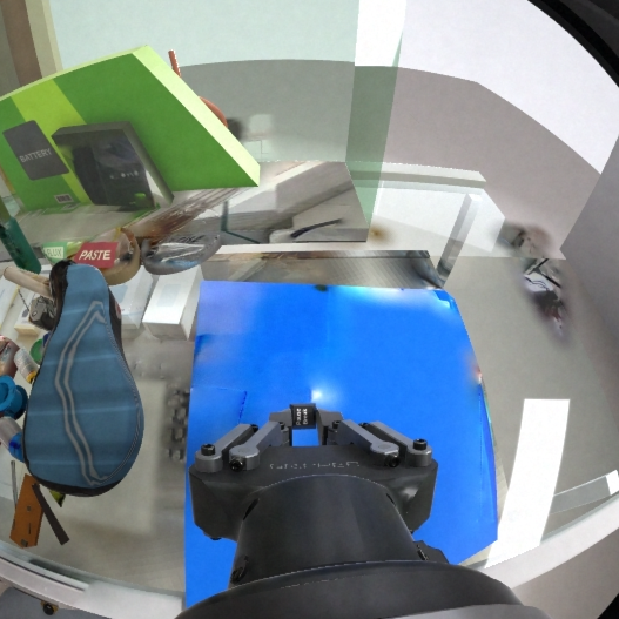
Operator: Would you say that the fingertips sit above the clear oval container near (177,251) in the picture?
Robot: no
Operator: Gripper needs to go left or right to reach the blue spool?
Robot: left
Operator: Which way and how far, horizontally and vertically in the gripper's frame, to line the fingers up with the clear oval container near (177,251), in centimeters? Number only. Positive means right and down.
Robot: (-13.9, -13.7)
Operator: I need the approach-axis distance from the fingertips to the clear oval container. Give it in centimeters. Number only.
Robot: 15.0
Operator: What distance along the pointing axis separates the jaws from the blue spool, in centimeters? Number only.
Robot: 1.3
